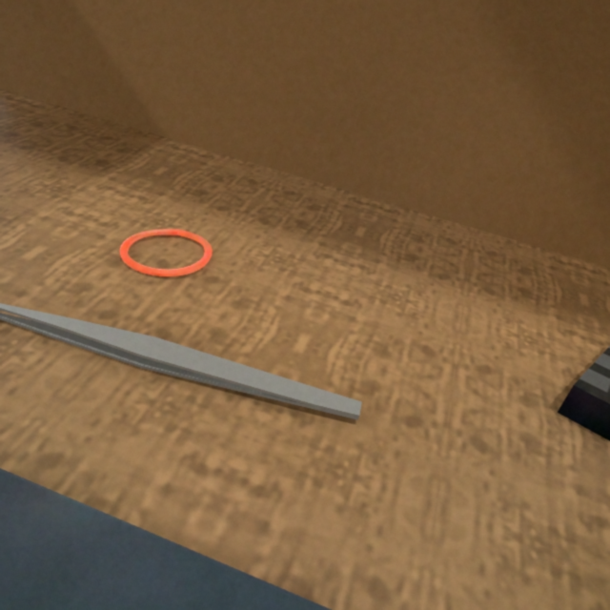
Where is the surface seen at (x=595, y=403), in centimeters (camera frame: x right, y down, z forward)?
(8.7, 3.0, 17.4)

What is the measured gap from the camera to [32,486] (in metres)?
0.125

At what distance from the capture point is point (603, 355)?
0.192 m

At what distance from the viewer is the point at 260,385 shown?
0.533ft

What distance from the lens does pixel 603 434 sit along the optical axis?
0.577 ft

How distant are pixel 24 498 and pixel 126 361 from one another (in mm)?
51

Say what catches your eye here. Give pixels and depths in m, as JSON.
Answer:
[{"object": "red rubber band", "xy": [207, 257], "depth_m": 0.216}, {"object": "metal prying tweezers", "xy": [196, 364], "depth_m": 0.164}]

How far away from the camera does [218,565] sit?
118mm

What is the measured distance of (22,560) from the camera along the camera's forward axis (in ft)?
0.366

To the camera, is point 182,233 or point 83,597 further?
point 182,233

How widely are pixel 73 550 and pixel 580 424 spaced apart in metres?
0.147

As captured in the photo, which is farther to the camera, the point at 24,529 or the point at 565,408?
the point at 565,408

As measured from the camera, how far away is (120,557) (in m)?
0.116

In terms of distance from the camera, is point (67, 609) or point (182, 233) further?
point (182, 233)

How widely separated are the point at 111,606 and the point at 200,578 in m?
0.017

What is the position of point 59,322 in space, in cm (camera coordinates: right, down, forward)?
(-7.1, 0.5, 16.7)

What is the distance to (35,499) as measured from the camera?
12.2 cm
